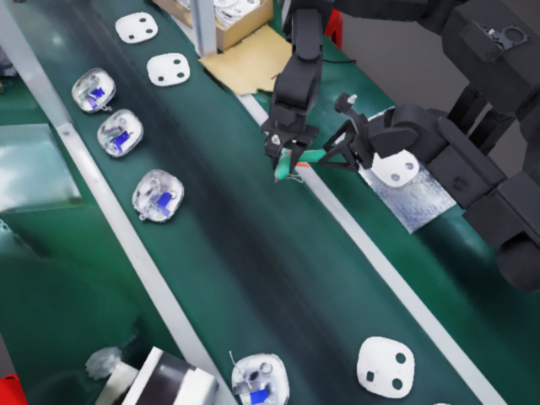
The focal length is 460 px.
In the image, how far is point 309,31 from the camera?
0.860m

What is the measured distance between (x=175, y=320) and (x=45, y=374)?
0.257 meters

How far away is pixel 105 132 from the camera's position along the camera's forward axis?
1.150m

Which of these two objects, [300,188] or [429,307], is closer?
[429,307]

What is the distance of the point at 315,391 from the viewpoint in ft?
2.929

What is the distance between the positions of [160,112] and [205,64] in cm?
18.2

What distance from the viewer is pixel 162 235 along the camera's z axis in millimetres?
1035

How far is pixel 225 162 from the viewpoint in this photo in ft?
3.717

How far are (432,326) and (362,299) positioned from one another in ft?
0.491

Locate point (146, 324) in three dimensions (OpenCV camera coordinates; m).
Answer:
(-0.248, 0.245, 0.921)

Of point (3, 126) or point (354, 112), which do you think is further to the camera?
point (3, 126)

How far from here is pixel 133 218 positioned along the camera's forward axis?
1.048m

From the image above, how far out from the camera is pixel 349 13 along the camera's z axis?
1.065 m

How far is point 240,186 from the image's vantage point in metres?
1.103

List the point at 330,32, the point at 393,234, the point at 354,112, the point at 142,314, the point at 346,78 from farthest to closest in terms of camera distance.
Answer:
the point at 330,32
the point at 346,78
the point at 393,234
the point at 142,314
the point at 354,112

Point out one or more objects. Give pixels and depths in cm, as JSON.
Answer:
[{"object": "grey metal post", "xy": [202, 37], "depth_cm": 118.7}]

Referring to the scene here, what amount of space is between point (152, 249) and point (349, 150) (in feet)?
1.590

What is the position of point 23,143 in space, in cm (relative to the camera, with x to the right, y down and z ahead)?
(-59.3, -14.3, 110.4)
